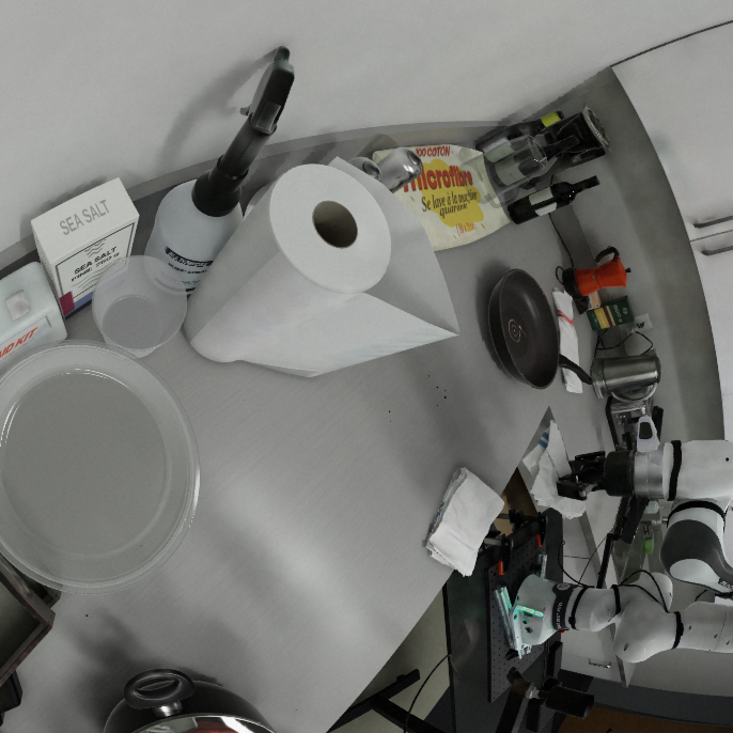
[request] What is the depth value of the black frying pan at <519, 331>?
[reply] 973 millimeters
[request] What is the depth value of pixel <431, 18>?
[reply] 306 millimeters
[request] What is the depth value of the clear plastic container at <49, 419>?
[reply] 324 millimeters
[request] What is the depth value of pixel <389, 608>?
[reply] 581 millimeters
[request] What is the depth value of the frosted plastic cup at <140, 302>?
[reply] 432 millimeters
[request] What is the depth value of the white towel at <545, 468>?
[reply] 580 millimeters
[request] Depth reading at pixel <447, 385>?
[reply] 758 millimeters
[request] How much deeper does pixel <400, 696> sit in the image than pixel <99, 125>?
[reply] 1362 millimeters
